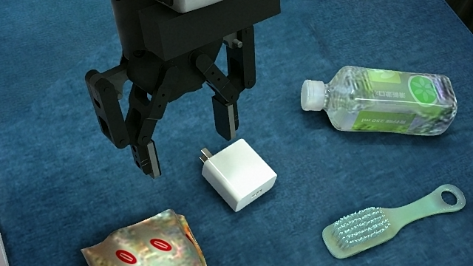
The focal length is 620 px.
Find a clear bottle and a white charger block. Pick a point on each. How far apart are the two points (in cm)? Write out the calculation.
Clear bottle: pixel (420, 112), depth ≈ 62.9 cm
White charger block: pixel (225, 169), depth ≈ 57.4 cm
Difference in the image plane ≈ 20.4 cm
Depth difference = 62.9 − 57.4 = 5.5 cm
Total distance = √(difference in the image plane² + depth difference²) = √(20.4² + 5.5²) = 21.1 cm
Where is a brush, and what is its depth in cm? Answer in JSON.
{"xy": [377, 230], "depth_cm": 58.7}
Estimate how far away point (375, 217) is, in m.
0.59
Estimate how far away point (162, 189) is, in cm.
58.3
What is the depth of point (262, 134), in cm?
63.8
